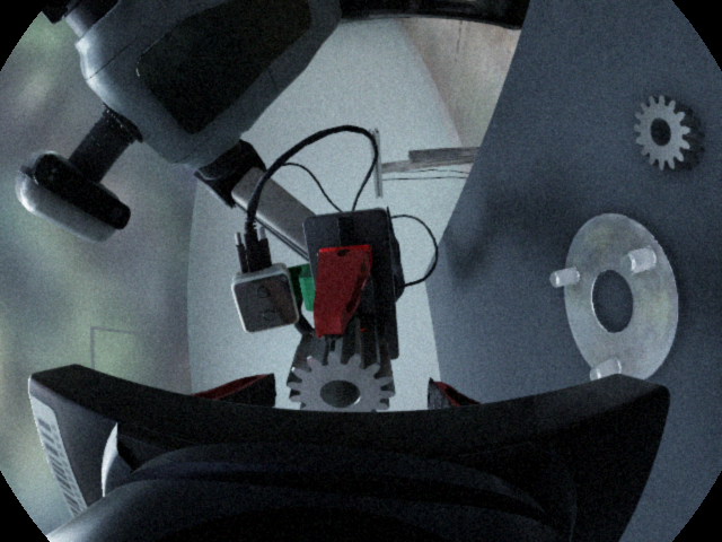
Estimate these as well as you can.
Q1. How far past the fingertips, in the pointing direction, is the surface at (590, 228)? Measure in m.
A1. ~0.058 metres.

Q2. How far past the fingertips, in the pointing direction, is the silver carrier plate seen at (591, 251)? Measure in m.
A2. ~0.063 metres.

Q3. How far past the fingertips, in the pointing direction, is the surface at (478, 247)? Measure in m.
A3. ~0.361 metres.

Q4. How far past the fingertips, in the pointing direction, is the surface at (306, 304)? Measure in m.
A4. ~0.083 metres.

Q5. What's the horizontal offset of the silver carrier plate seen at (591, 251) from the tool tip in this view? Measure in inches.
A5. 7.7 inches to the right.

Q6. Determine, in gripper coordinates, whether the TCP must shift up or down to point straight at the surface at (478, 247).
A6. Up.

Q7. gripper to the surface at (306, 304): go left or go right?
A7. Left.

